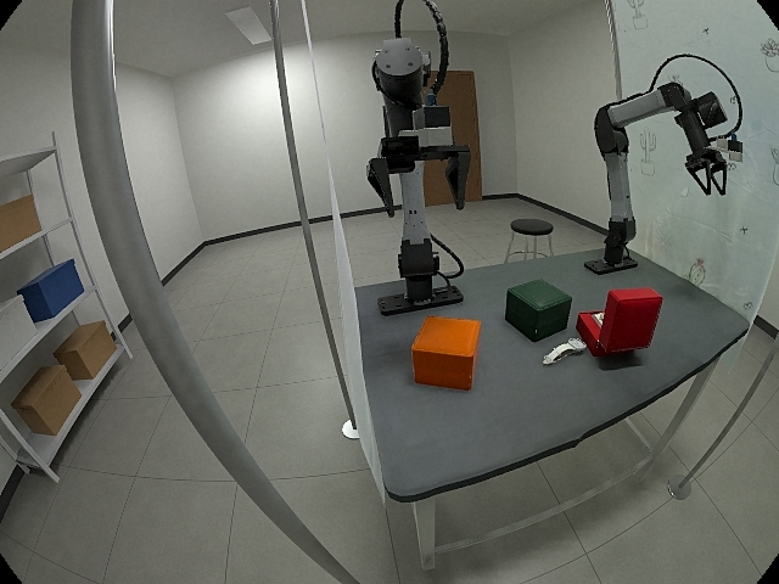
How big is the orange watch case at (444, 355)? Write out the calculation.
True size: about 12.0 cm
Opposite edges: (441, 386), (448, 317)
Size in the image = sqrt((448 - 441)^2 + (386 - 317)^2) = 69 px
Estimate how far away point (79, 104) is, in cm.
7.3
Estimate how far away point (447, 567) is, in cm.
74.5
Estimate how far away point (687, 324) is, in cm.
53.0
